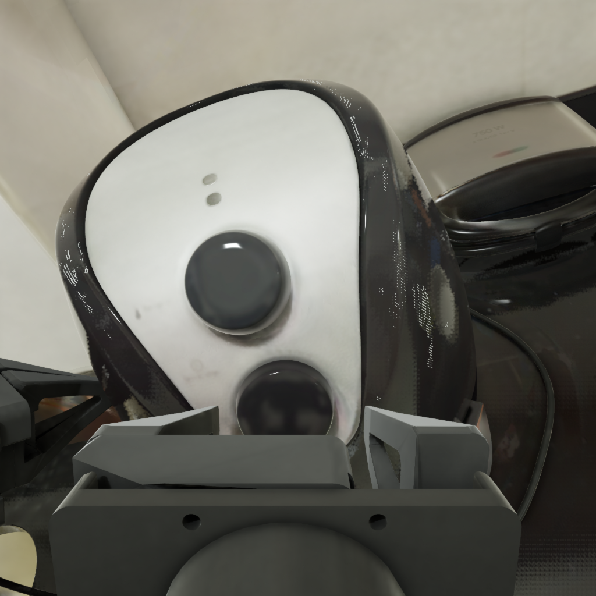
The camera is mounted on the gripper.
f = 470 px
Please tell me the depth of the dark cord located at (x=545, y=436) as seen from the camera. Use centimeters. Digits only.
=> 39.9
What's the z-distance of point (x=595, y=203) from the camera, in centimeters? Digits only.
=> 50.0
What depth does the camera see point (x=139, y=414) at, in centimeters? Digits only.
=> 23.7
